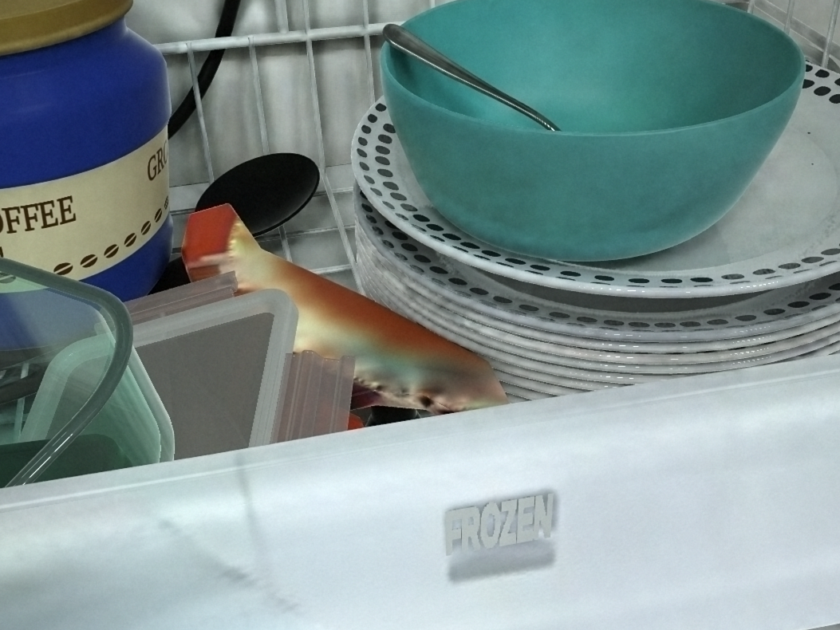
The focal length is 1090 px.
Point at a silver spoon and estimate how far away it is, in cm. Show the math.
Position in the image: (402, 40)
Opposite edges: (382, 28), (555, 124)
Apparent size = sqrt((555 - 382)^2 + (124 - 28)^2) = 198 px
Physical size: about 8.4 cm
Depth = focal length * physical size / apparent size = 1090 * 8.4 / 198 = 46.2 cm
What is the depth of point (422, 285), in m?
0.458
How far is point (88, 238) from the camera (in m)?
0.508
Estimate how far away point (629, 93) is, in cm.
52.3
